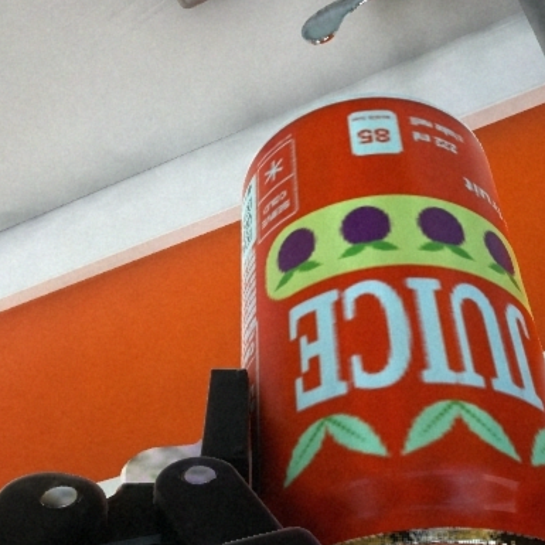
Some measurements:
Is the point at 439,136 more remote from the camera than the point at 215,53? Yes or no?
No
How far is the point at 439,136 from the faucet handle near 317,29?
Straight line: 18.5 in.
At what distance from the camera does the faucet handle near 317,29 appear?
Maybe 24.5 in.
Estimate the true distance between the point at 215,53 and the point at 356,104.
23.1 in
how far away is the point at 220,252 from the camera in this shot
Looks like 28.2 in.
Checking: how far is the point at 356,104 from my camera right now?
It's roughly 7.1 in from the lens.
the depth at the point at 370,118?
Approximately 6.9 in.
